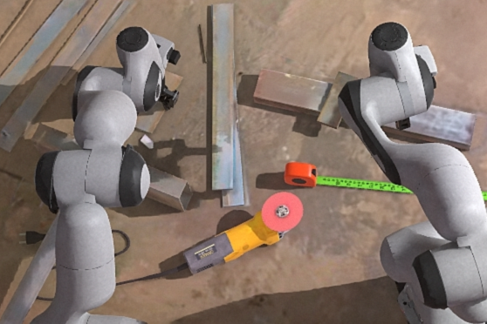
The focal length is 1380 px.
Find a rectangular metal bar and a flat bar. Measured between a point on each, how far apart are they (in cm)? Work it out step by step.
Rectangular metal bar: pixel (273, 85), depth ~ 325.4 cm
Flat bar: pixel (223, 143), depth ~ 322.8 cm
Difference in the image plane ~ 17.7 cm
Depth difference = 325.4 - 322.8 = 2.6 cm
Total distance = sqrt(difference in the image plane**2 + depth difference**2) = sqrt(17.7**2 + 2.6**2) = 17.9 cm
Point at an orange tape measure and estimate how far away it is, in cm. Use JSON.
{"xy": [305, 177], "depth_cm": 313.0}
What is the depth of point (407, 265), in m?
2.680
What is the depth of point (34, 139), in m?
3.164
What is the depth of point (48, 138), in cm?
316.5
